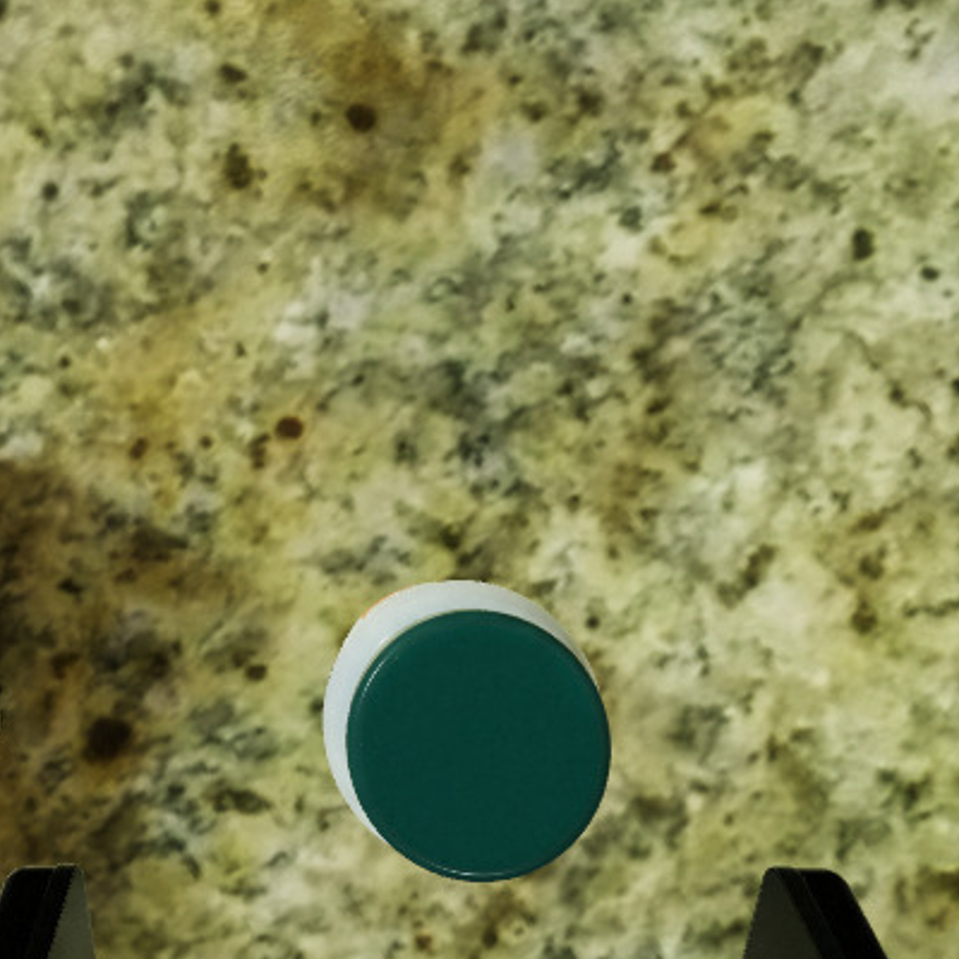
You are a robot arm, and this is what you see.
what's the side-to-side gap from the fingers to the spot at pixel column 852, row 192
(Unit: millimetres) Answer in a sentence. The side-to-side move that centers the gripper on the spot at pixel column 852, row 192 is 128 mm right.
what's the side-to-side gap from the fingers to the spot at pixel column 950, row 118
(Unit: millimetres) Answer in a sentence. The side-to-side move that centers the gripper on the spot at pixel column 950, row 118 is 155 mm right.
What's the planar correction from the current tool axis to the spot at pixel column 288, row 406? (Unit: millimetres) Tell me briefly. It's 23 mm left and 12 mm down.
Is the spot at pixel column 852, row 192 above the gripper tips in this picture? Yes.
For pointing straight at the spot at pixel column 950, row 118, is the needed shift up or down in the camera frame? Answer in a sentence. In the camera picture, the vertical way to aim at the spot at pixel column 950, row 118 is up.
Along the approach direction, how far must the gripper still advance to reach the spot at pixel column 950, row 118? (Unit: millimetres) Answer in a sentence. Projected onto the approach axis, the distance from the fingertips to the spot at pixel column 950, row 118 comes to 199 mm.
